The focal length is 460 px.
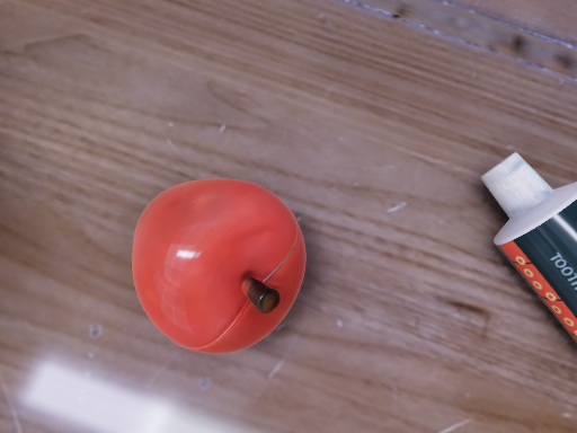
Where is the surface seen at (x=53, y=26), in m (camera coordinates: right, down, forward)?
(-0.107, -0.087, 0.210)

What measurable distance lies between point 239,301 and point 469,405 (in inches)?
4.04

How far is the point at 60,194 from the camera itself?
0.188 metres

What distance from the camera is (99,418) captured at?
165 millimetres

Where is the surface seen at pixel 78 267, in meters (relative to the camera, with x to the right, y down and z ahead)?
(-0.082, 0.020, 0.180)

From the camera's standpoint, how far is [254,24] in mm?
219

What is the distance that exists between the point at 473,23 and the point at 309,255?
0.477 feet

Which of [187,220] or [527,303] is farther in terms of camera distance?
[527,303]

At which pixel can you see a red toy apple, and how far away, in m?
(248, 254), 0.134 m

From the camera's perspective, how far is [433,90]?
21.6cm

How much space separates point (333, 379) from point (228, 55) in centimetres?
14.8

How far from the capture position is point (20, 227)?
18.3cm

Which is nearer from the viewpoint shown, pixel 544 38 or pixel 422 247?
pixel 422 247

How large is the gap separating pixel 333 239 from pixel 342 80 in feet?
0.250

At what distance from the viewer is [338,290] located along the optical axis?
185 mm

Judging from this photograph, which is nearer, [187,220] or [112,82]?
[187,220]

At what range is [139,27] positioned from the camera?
8.40 inches

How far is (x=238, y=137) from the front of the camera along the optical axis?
201 mm
